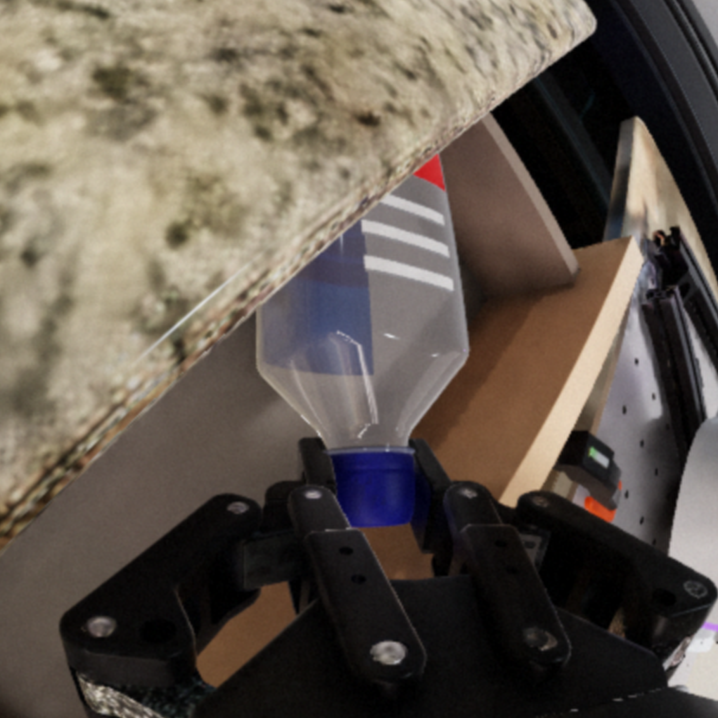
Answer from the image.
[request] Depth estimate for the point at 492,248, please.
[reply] 284 millimetres
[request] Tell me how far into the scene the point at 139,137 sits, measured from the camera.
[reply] 71 millimetres
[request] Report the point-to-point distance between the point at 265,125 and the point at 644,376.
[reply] 329 millimetres
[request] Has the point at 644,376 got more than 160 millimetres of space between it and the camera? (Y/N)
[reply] Y
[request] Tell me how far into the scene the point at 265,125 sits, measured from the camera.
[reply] 85 millimetres
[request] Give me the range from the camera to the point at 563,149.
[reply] 923 millimetres
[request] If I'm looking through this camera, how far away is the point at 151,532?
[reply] 185 millimetres
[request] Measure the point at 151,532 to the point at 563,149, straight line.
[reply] 1029 millimetres
